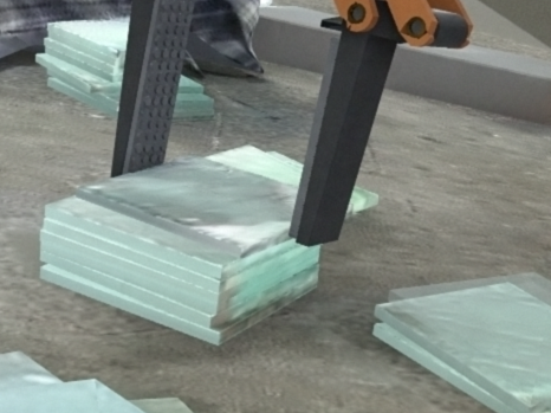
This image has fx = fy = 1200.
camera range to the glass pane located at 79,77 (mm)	586
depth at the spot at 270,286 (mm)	385
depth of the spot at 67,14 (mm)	646
